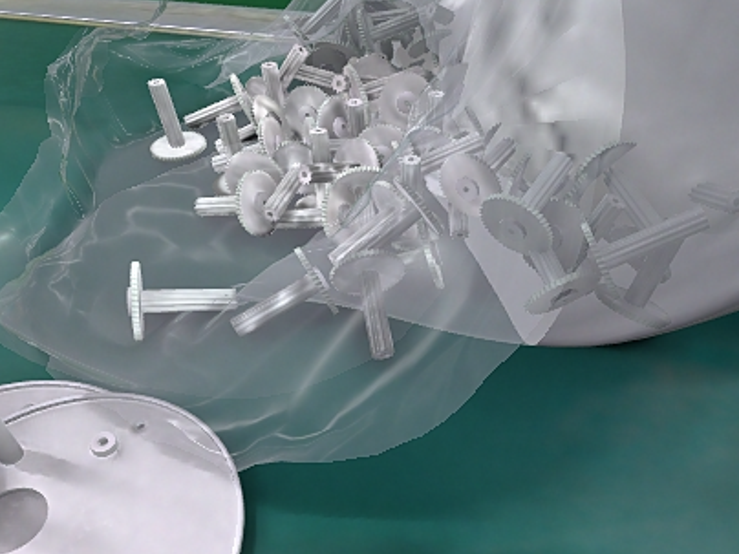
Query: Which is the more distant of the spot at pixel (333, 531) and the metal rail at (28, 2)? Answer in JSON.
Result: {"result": "metal rail at (28, 2)"}
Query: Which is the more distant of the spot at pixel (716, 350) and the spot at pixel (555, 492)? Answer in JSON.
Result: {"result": "spot at pixel (716, 350)"}
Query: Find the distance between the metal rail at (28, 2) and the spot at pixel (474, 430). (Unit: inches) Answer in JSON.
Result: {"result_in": 15.3}
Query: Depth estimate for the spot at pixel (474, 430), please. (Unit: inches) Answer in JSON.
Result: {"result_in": 5.1}
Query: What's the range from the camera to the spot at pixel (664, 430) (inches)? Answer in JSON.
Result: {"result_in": 4.9}
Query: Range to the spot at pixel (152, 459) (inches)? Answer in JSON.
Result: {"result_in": 4.8}
